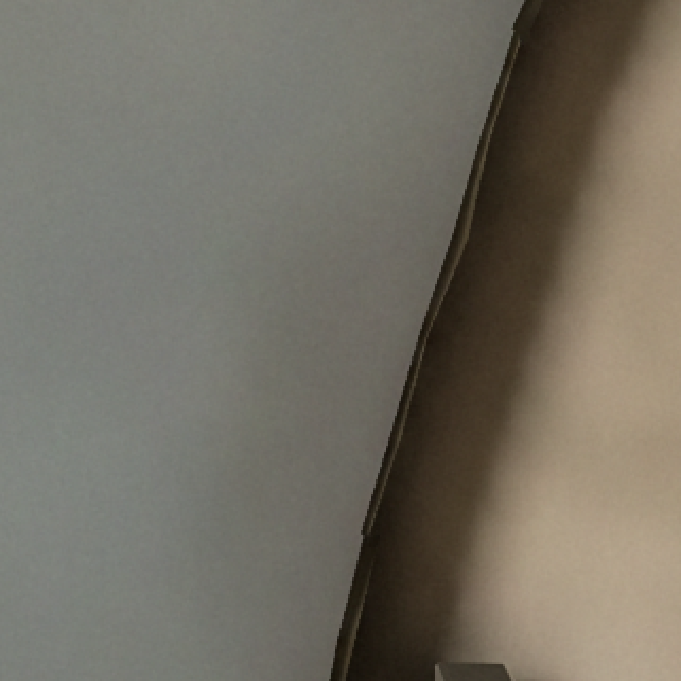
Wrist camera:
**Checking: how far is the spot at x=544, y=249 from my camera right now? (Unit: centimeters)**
The estimated depth of the spot at x=544, y=249 from the camera is 15.9 cm.

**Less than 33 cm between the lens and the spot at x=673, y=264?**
Yes.

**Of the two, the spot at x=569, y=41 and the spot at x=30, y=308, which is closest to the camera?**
When the spot at x=569, y=41 and the spot at x=30, y=308 are compared by distance to the camera, the closer is the spot at x=30, y=308.

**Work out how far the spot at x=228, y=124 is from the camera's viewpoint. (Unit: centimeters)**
The camera is separated from the spot at x=228, y=124 by 13.7 cm.

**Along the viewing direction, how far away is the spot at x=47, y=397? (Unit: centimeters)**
Seen from the camera, the spot at x=47, y=397 lies at a depth of 13.7 cm.

